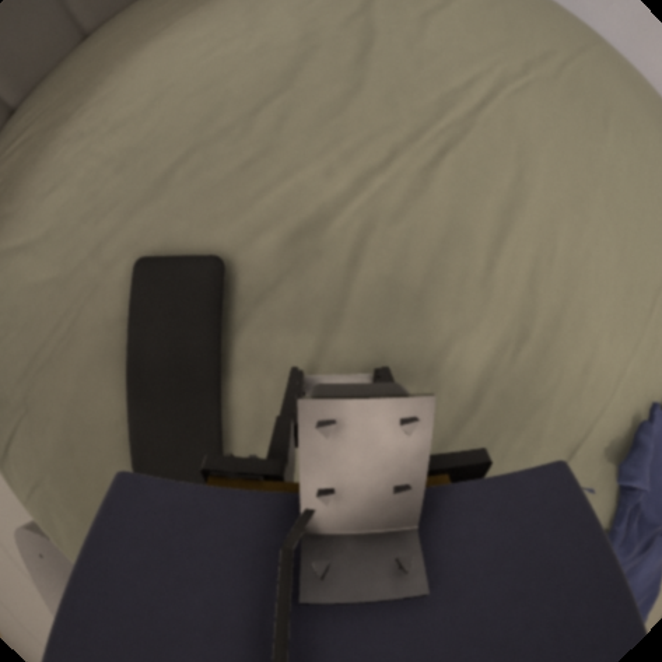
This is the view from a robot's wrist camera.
### Work out how far pixel <503, 219> is from the camera's viewpoint. [inches] Tell me briefly.
It's about 7.9 in away.

### Work out how far pixel <157, 154> is from the camera's viewpoint. [inches] Tell me briefly.
It's about 7.7 in away.

### Work out how far pixel <115, 361> is from the camera's viewpoint. [inches] Tell me briefly.
It's about 7.2 in away.

### Work out how far pixel <528, 262> is from the camera's viewpoint. [inches] Tell me briefly.
It's about 7.8 in away.

### Work out how far pixel <251, 38> is from the camera's viewpoint. [inches] Tell me briefly.
It's about 8.2 in away.

### Work out how far pixel <66, 358> is from the camera's viewpoint. [inches] Tell me briefly.
It's about 7.2 in away.

### How far is pixel <60, 396> from me, looking through this camera (inches)? Tell me briefly.
I'd estimate 7.1 in.

### Checking: how far is pixel <60, 396> from pixel <66, 358> (inches)? Tell me briefly.
I'd say 1.3 in.

